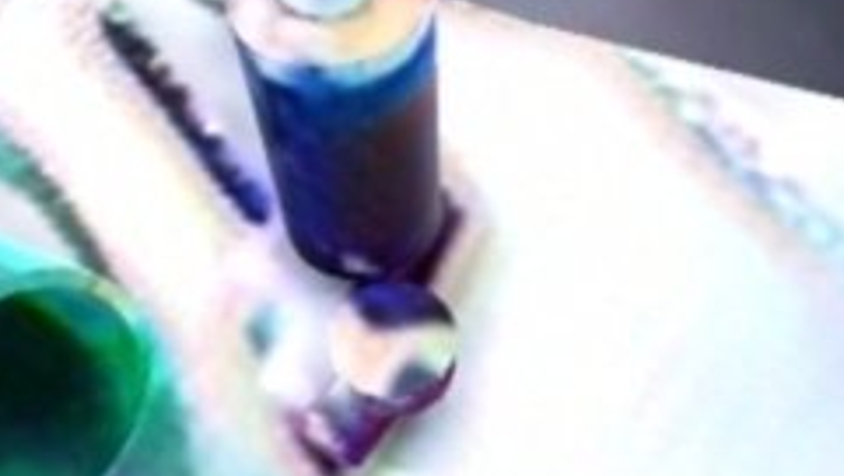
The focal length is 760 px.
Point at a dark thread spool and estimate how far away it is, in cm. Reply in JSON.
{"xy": [348, 78], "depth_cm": 10.6}
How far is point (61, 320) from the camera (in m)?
0.137
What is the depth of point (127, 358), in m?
0.135
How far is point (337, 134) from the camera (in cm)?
11.6
